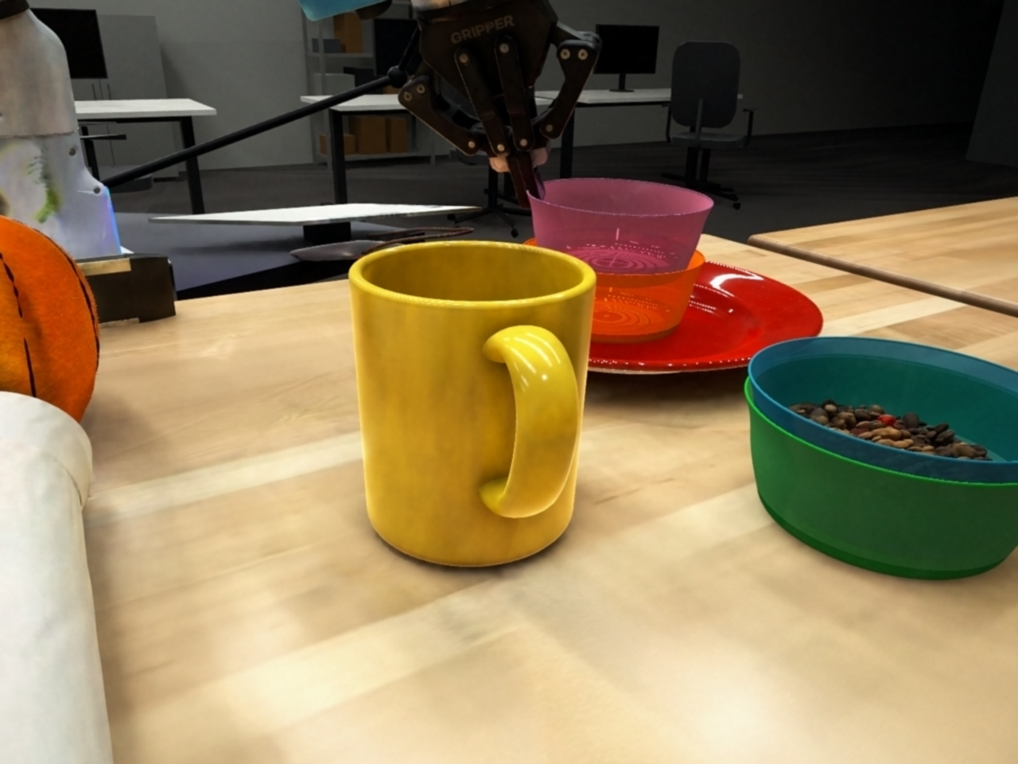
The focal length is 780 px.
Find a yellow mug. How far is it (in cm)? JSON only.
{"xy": [480, 325], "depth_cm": 24.1}
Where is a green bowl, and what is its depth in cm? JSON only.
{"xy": [927, 543], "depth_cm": 26.7}
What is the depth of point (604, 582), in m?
0.277
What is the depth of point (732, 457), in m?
0.367
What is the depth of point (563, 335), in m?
0.256
